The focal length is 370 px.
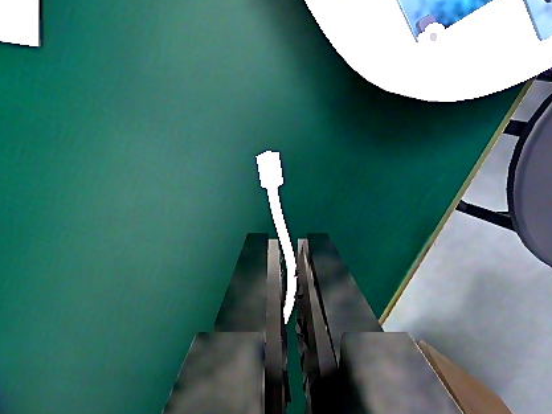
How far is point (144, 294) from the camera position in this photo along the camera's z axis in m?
0.134

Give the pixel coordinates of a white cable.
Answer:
(272, 164)

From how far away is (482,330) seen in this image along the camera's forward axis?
40.67 inches

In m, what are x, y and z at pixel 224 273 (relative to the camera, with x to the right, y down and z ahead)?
(-0.018, 0.023, 0.132)

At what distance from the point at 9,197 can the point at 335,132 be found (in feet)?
0.359

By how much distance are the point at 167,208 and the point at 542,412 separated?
4.646 feet

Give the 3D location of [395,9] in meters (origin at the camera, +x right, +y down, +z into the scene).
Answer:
(0.034, -0.056, 0.105)

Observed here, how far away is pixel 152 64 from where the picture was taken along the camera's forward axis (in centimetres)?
11.1

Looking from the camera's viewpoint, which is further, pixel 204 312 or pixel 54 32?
pixel 204 312

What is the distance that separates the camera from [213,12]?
0.107 metres

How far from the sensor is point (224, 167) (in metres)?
0.121

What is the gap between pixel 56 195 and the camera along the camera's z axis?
0.403ft

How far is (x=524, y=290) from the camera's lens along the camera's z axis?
39.29 inches

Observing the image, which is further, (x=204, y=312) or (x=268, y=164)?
(x=204, y=312)

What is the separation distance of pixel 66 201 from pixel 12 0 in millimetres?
61

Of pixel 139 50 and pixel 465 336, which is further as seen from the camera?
pixel 465 336

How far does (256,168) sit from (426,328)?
3.466ft

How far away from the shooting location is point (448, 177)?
123mm
